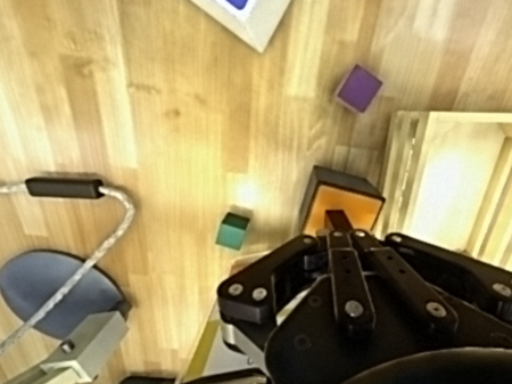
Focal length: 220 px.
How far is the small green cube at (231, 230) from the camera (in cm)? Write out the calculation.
Real size ~ 3.4 cm
Edges: (227, 247), (237, 214)
Size in pixels = sqrt((237 - 227)**2 + (247 - 214)**2) = 34 px
Depth = focal length * real size / size in pixels = 220 * 3.4 / 34 = 22.0 cm
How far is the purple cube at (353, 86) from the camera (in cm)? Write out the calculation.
Real size ~ 2.8 cm
Edges: (342, 79), (373, 100)
Size in pixels = sqrt((373 - 342)**2 + (100 - 79)**2) = 37 px
Depth = focal length * real size / size in pixels = 220 * 2.8 / 37 = 16.6 cm
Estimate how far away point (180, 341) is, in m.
0.303
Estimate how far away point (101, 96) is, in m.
0.193
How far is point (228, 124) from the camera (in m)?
0.200
